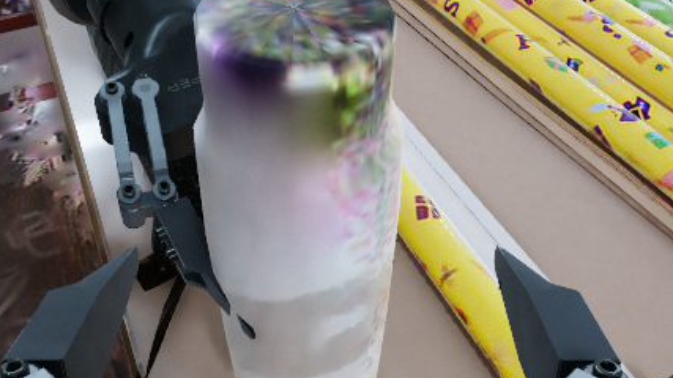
- Can you tell me how I should move the hand, sideways, vertically and forward or back, to get to point <221, 0>? Measure in centimetres. A rough figure will do.
= left 3 / up 7 / forward 1
- From the fingertips, how far forward (along the gripper axis) is the brown strip at <639, 197>? Measure in centimetres. A rough figure will do. Leave out the unit.
= 22
- fingertips to the yellow tube at <596, 35> under 20 centimeters? Write 1 for yes and 0 for no.
= 0
- Distance the end effector must still advance to draw level with point <555, 14>? Measure in centimetres. A rough figure will do. Leave out the unit.
= 37
- Estimate how much forward motion is left before the fingertips come level with point <156, 150>. Measure in centimetres. A rough figure will do. Leave out the unit.
= 6
- How far left or right should I steer the arm to line up with the brown strip at <639, 197>? Measure in centimetres. A rough figure will do.
= right 21
- In order to align with point <156, 150>, should the arm translate left or right?
= left
- gripper has to go right for point <555, 14>? Write 1 for yes and 0 for no.
= 1
